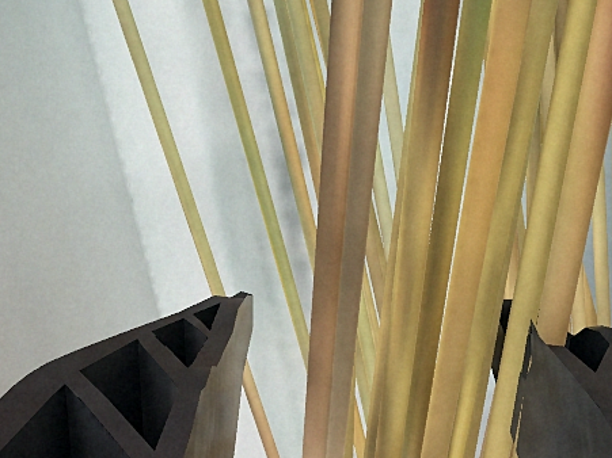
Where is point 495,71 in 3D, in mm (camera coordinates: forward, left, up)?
(88, -16, 13)

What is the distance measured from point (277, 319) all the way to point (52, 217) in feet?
0.213

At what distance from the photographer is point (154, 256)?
0.767ft

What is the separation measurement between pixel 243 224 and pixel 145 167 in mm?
25

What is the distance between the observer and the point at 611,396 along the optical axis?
8.9 centimetres

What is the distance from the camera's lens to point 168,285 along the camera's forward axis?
238 mm

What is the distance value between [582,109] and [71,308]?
135 mm

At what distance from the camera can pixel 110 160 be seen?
0.718 feet

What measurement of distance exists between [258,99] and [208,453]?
0.134 metres

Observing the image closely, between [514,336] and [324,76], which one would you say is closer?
[514,336]

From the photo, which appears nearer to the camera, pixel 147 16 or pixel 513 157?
pixel 513 157

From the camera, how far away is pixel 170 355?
0.098 meters

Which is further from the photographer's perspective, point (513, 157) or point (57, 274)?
point (57, 274)

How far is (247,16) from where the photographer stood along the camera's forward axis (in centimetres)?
21.0

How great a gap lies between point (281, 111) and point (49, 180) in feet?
0.149

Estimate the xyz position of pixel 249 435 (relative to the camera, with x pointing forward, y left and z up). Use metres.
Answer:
(0.259, 0.014, -0.051)

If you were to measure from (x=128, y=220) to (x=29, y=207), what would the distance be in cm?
3.7

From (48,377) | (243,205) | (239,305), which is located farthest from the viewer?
(243,205)

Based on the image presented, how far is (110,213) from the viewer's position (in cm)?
21.9

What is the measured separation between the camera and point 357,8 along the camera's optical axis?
0.094m

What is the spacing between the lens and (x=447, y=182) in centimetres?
11.6

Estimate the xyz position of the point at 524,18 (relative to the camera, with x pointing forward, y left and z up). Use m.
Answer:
(0.086, -0.018, 0.017)

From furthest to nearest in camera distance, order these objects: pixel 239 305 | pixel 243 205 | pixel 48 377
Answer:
1. pixel 243 205
2. pixel 239 305
3. pixel 48 377
